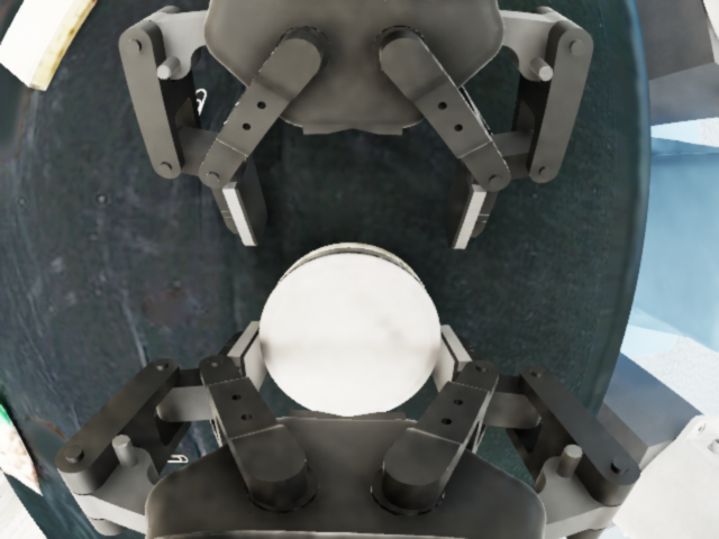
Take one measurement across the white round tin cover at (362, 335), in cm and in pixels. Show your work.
True size ~ 7.1 cm
Opposite edges: (259, 335), (440, 335)
Size in pixels = 440 - 259 = 181 px
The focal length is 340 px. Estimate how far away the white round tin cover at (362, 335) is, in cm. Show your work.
Depth = focal length * true size / size in pixels = 340 * 7.1 / 181 = 13.3 cm
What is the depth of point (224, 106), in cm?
15.6
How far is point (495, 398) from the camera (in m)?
0.10
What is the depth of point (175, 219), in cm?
17.0
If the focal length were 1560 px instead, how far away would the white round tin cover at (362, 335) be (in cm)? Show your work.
Depth = focal length * true size / size in pixels = 1560 * 7.1 / 181 = 61.2 cm
